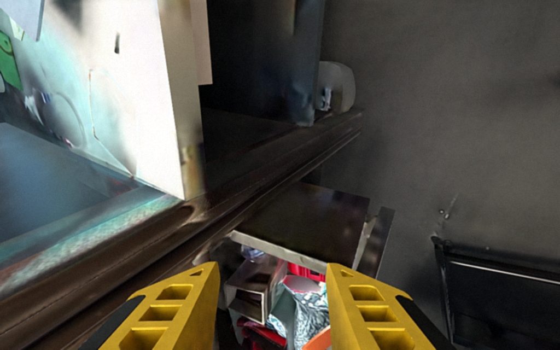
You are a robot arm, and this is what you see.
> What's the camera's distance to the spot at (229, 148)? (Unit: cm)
Around 35.1 cm.
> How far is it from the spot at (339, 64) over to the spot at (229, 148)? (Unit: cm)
Around 40.5 cm.
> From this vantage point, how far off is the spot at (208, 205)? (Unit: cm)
Around 23.8 cm.
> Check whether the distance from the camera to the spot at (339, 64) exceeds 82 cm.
No.
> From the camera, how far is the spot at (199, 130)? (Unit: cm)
Around 20.6 cm.
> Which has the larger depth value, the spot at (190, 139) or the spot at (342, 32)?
The spot at (342, 32).
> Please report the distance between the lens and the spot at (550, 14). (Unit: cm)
Around 45.7 cm.
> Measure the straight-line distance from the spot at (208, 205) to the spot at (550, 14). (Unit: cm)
Around 68.4 cm.
